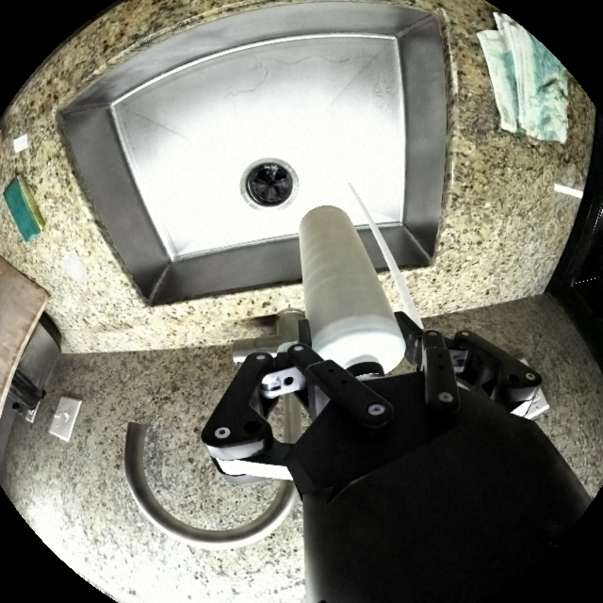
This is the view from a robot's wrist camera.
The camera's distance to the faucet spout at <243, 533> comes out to 16.3 cm.
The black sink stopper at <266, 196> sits 44.5 cm from the camera.
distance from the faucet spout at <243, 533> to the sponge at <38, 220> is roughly 55.1 cm
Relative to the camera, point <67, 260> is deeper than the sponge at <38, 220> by 7.4 cm.
